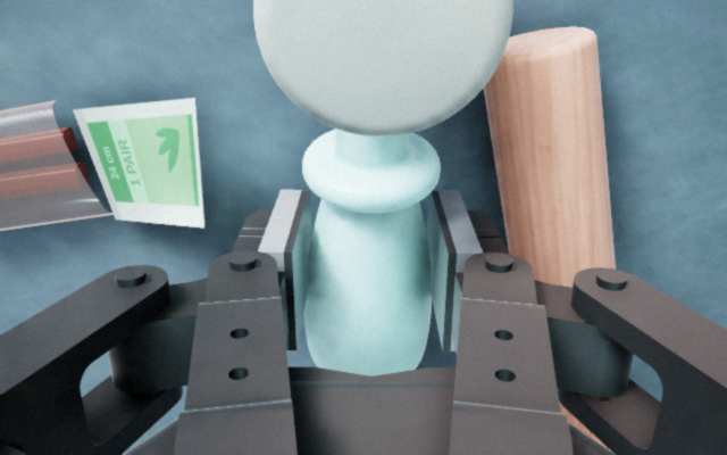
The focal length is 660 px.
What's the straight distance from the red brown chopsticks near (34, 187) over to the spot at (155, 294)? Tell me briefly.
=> Around 7.5 centimeters.
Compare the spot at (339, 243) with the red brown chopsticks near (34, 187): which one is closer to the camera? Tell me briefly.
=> The spot at (339, 243) is the nearer one.
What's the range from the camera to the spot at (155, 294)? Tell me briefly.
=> Somewhere near 11.0 centimeters.
